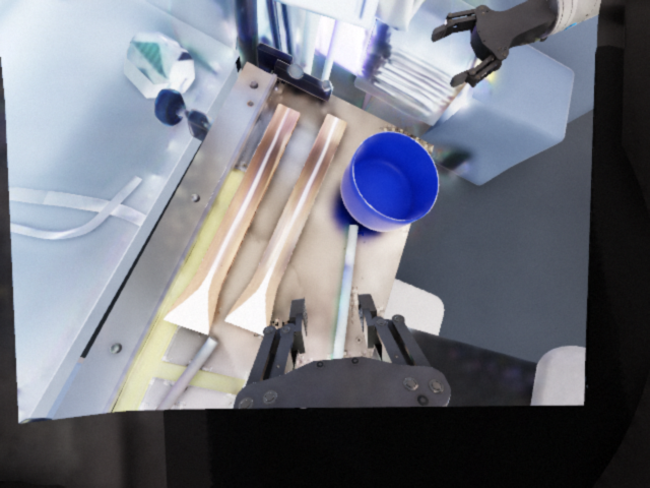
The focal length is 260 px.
Give the depth of the long thin rod located at (185,380) relative to the camera. (Unit: centimeters) Use a full sentence.
The picture puts the long thin rod located at (185,380) at a depth of 28.9 centimetres.
How far is the long brown strip located at (223,246) from me, looking through this camera? (Unit: centimeters) Use a full sentence.
The camera sees the long brown strip located at (223,246) at a depth of 32.1 centimetres.
Depth check: is pixel (565,292) in front of the blue round container located at (382,166) from the camera's point of view?
Nope.
Work out how far the loose white strip located at (34,197) is from the camera's viewpoint. (Unit: centimeters) Use a full sentence.
The loose white strip located at (34,197) has a depth from the camera of 48.2 centimetres.
How do pixel (149,338) and pixel (522,255) compare, which is closer to the camera? Use a full sentence.
Of pixel (149,338) and pixel (522,255), nearest the camera position is pixel (149,338).
distance camera pixel (480,337)
(Unit: centimeters) Use a full sentence.
Pixel (480,337) is at a depth of 133.2 centimetres.
How far does the long thin rod located at (185,380) sit from the loose white strip located at (34,197)? (Unit: centimeters) Use a full sentence.
The segment joining the loose white strip located at (34,197) and the long thin rod located at (185,380) has a length of 48.8 centimetres.
What distance is pixel (391,73) from the camera at? (Unit: centimeters) Use a full sentence.
The camera is separated from pixel (391,73) by 102.7 centimetres.
